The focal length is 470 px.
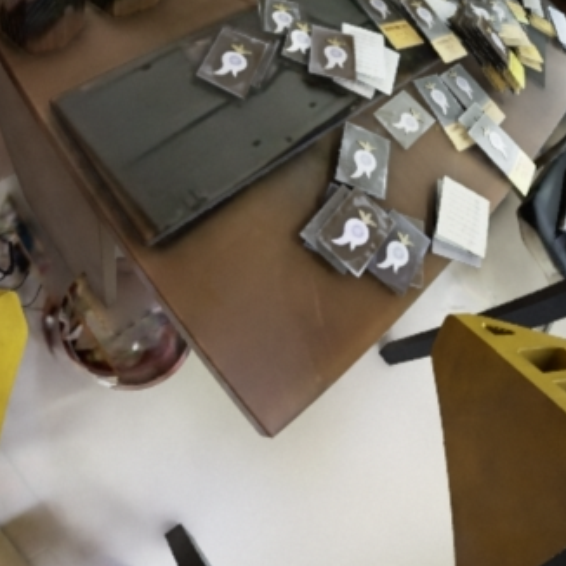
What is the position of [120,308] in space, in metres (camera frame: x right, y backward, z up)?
(-0.258, -0.720, -0.045)

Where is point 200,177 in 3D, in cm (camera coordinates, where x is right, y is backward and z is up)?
(-5.4, -29.7, 6.8)

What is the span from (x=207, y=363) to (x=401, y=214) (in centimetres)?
19.0

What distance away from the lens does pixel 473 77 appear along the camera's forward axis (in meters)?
0.459

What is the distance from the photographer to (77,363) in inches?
25.02

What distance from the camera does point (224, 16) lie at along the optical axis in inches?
14.41

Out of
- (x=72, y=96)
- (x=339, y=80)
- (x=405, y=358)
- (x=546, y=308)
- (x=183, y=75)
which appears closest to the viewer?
(x=72, y=96)

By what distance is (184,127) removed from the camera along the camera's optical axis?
303mm

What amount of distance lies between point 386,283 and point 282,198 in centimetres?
9.8

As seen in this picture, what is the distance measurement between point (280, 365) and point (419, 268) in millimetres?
135

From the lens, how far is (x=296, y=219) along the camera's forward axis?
0.334 metres

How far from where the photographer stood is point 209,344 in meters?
0.290

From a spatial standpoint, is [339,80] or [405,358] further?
[405,358]

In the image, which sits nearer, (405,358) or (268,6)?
(268,6)

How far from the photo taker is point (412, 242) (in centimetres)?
35.4

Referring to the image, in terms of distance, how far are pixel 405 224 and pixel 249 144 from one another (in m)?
0.137

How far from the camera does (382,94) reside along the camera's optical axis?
38.0 centimetres

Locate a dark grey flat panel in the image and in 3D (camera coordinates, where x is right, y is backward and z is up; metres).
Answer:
(190, 136), at (-0.063, -0.302, 0.099)
